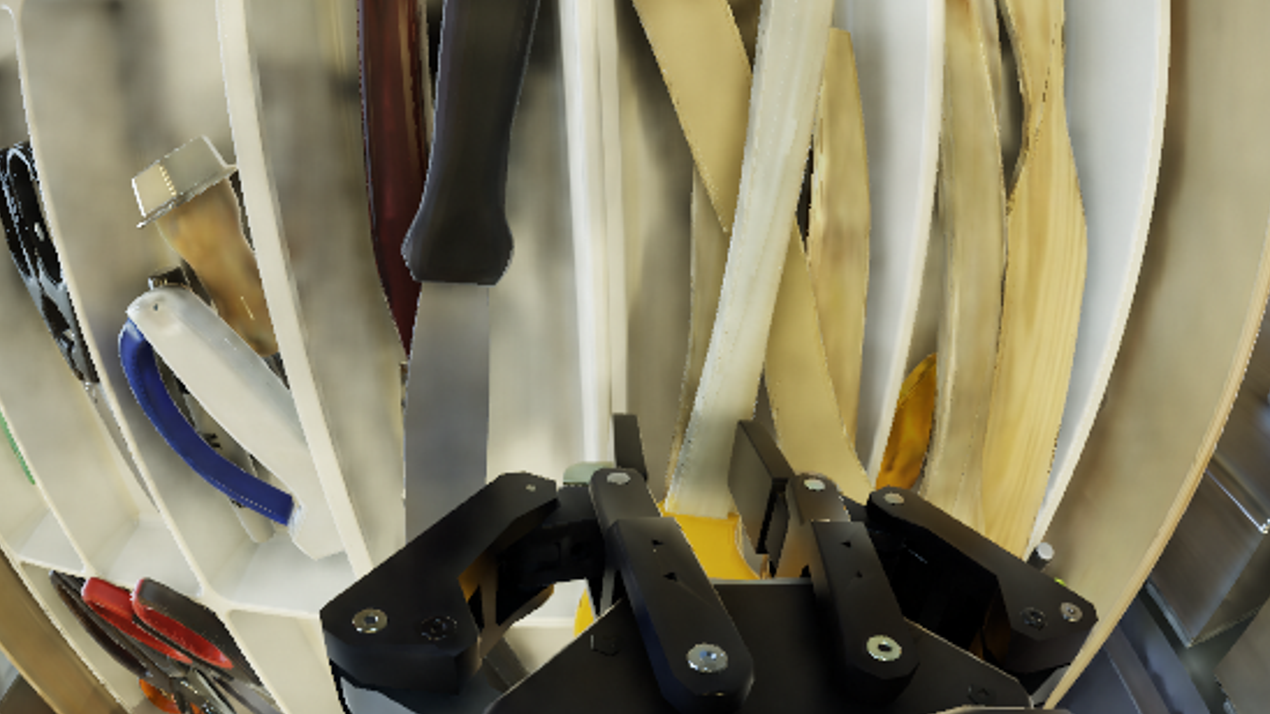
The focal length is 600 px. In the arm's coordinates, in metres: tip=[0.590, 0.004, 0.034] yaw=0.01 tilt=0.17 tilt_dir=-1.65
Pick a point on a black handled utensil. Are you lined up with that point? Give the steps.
Black handled utensil: at (460, 263)
Where the gripper would land: (666, 363)
Offset right in the image ≈ -0.068 m
Offset up in the image ≈ 0.044 m
Image right, in the arm's axes = (cos(yaw), sin(yaw)) = (cos(0.01), sin(0.01)) = (1.000, 0.010)
Image up, in the arm's axes = (-sin(yaw), cos(yaw)) = (-0.010, 1.000)
Move = offset right · image right + offset up · image up = -0.068 · (1.000, 0.010) + 0.044 · (-0.010, 1.000) = (-0.068, 0.043) m
Goal = tip + move = (0.590, 0.004) + (-0.068, 0.043) = (0.522, 0.047) m
Distance to move = √((-0.068)² + 0.043²) = 0.080 m
Lined up (within 0.02 m)? 0.080 ≥ 0.02, so no
